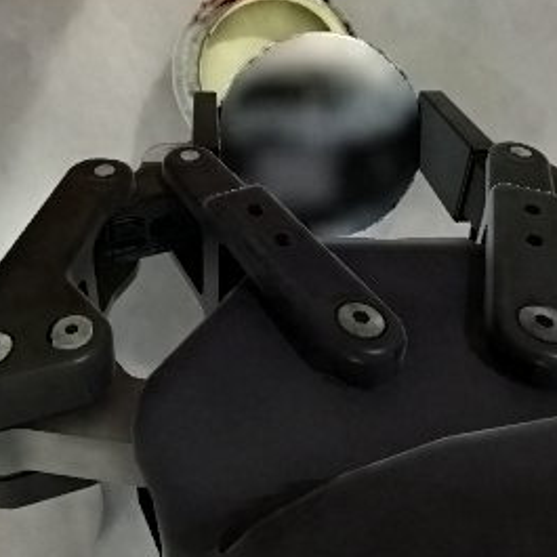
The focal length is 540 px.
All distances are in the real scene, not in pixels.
Query: Tell me how far it is between the spot at pixel (97, 364) and the spot at pixel (379, 13). No need to be exact. Spell it out.
Result: Twenty-two centimetres.
Query: Tell me how far it is between the spot at pixel (484, 57) and the spot at pixel (339, 108). No need to be exact. Spell it out.
Result: Fourteen centimetres.
Query: Tell me how far it is between the spot at pixel (385, 347) and the spot at pixel (366, 143). No need to be exact. Spell it out.
Result: Ten centimetres.
Query: Looking at this photo, what's the depth of the spot at pixel (217, 85)? No need to be exact. Spell it out.
Result: Twenty centimetres.
